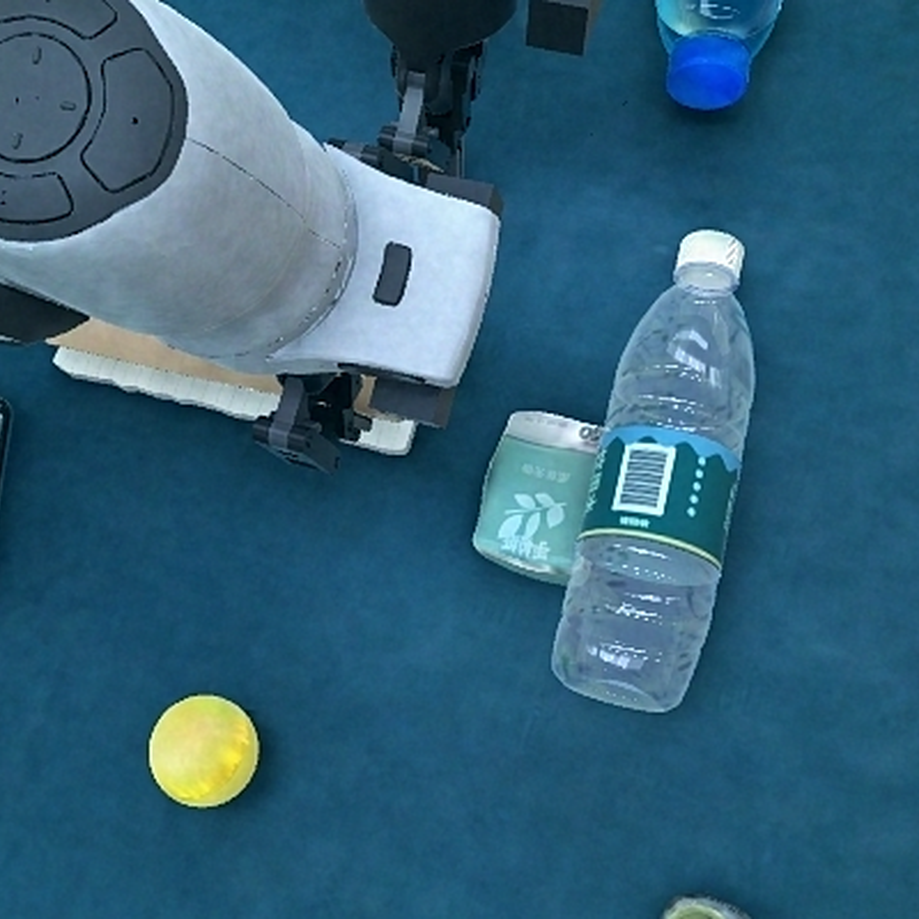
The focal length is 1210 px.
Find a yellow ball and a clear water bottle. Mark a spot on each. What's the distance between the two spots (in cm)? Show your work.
Yellow ball: at (196, 759), depth ≈ 54.7 cm
Clear water bottle: at (646, 632), depth ≈ 51.2 cm
Offset across the image ≈ 20.5 cm
Depth offset = 54.7 - 51.2 = 3.5 cm
Total distance = √(offset across the image² + depth offset²) = √(20.5² + 3.5²) = 20.8 cm
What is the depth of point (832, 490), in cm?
57.9
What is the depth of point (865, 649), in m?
0.550
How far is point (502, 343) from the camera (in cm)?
64.4
